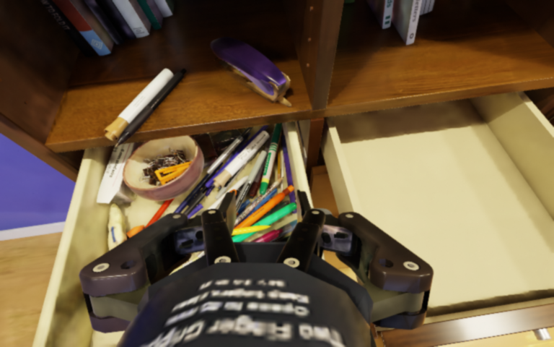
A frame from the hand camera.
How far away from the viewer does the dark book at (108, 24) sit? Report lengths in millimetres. 386 millimetres.
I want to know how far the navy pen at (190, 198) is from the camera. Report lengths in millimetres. 398 millimetres.
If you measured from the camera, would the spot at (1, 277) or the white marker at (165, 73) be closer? The white marker at (165, 73).
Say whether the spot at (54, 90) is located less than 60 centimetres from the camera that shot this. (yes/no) Yes.
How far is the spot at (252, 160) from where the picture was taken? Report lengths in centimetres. 43.5 centimetres.
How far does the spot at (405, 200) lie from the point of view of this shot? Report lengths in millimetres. 395 millimetres.
